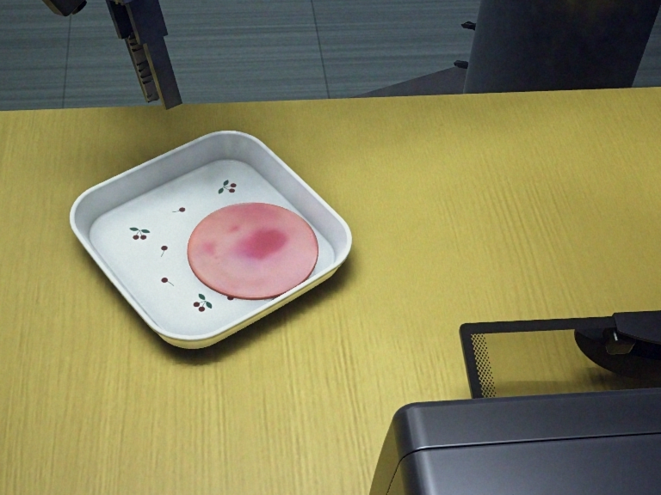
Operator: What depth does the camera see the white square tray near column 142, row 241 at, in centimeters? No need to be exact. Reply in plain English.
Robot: Roughly 65 cm.
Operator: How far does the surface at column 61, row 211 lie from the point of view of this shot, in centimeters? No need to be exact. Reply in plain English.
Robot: Around 67 cm.
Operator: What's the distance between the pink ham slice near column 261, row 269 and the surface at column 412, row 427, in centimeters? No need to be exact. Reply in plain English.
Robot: ~30 cm
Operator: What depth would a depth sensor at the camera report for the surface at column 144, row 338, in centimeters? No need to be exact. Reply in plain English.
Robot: Roughly 60 cm from the viewpoint.
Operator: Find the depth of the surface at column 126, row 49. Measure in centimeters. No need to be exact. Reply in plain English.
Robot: The depth is 198 cm.
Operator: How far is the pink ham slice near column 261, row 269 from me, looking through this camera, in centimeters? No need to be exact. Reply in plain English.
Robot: The depth is 63 cm.
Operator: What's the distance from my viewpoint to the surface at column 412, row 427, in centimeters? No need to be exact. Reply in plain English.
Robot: Depth: 35 cm.
